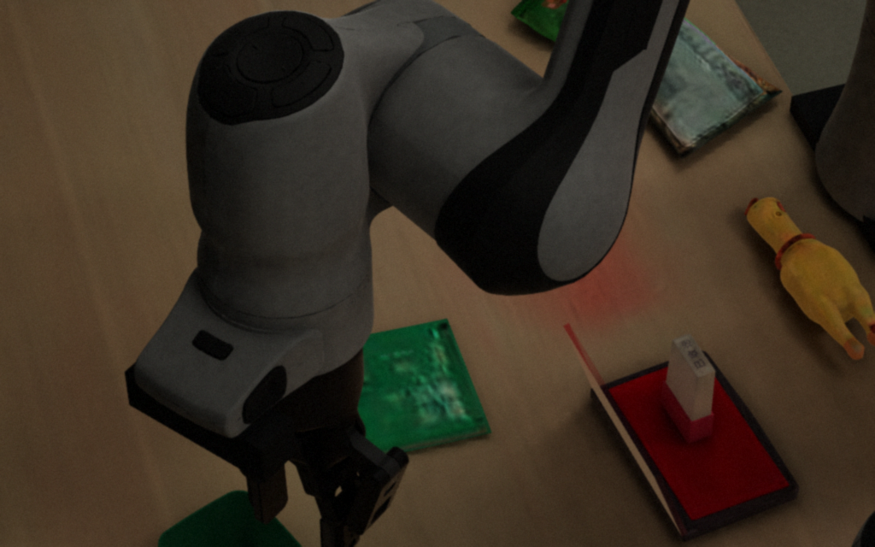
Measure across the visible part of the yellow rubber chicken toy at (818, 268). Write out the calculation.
Physical span ≈ 4.3 cm
Edges: (788, 292), (839, 253)
Apparent span = √((839 − 788)² + (292 − 253)²) = 64 px
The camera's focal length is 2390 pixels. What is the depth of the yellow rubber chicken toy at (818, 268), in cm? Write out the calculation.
Depth = focal length × physical span ÷ apparent span = 2390 × 4.3 ÷ 64 = 160.6 cm
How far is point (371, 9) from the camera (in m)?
1.186
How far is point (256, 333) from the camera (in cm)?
118.4
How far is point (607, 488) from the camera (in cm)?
150.4
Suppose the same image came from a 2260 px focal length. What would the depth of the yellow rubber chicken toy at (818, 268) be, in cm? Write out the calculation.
Depth = focal length × physical span ÷ apparent span = 2260 × 4.3 ÷ 64 = 151.8 cm
